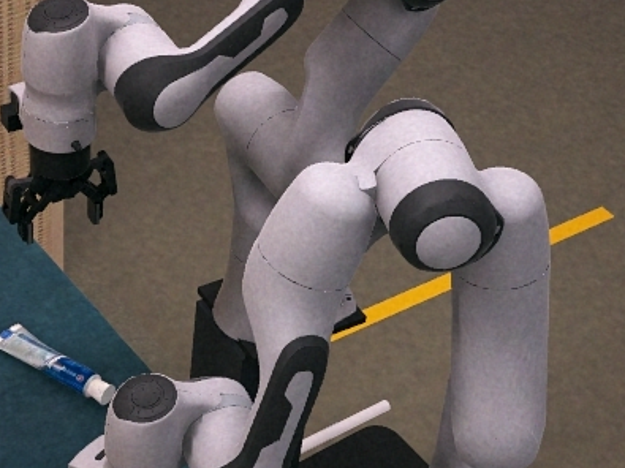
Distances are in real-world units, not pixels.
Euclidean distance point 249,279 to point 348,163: 0.16 m
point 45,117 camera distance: 1.76 m
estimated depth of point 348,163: 1.55 m
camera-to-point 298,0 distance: 1.77 m
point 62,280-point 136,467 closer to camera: point 136,467
